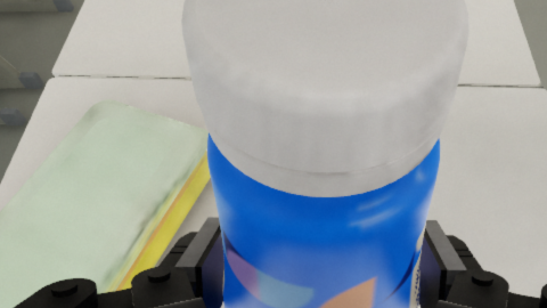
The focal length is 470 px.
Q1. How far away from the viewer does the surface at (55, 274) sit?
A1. Looks like 25.3 cm.

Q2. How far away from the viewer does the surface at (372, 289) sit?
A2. Looks like 9.3 cm.

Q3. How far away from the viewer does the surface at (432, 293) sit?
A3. Looks like 11.9 cm.

